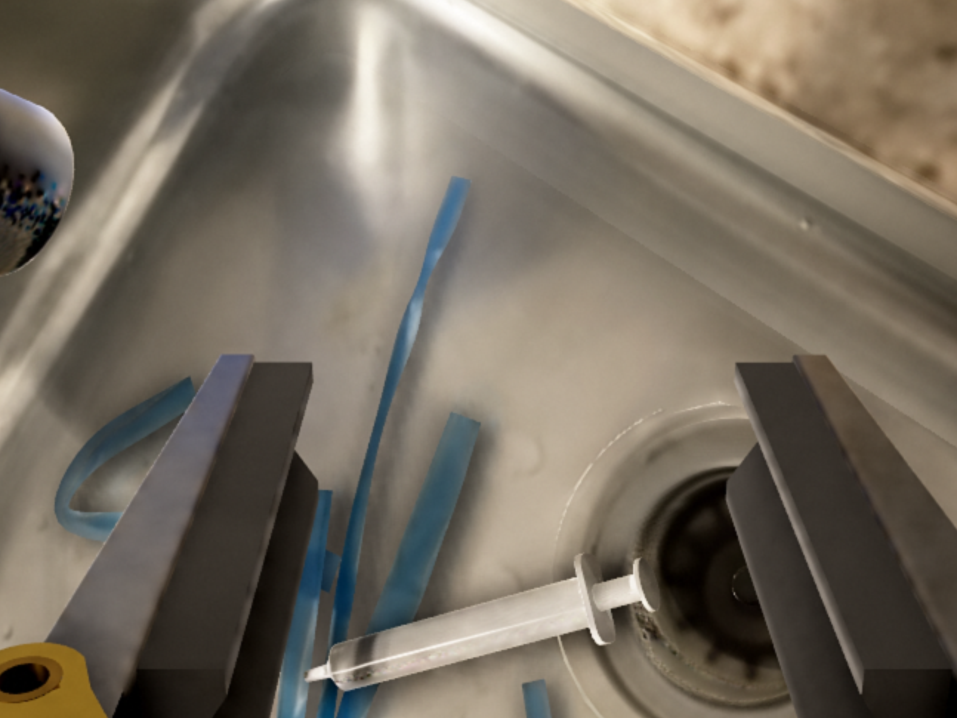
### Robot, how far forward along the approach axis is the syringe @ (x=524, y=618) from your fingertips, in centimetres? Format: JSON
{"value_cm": 18.9}

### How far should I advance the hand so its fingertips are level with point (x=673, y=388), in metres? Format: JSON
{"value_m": 0.226}

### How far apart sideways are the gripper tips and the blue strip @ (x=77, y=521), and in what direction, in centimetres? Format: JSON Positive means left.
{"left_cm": 15.3}

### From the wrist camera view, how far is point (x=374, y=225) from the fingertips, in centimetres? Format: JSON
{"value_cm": 31.1}

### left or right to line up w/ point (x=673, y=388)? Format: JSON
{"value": "right"}

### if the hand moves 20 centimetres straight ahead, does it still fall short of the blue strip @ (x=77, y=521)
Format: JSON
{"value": true}

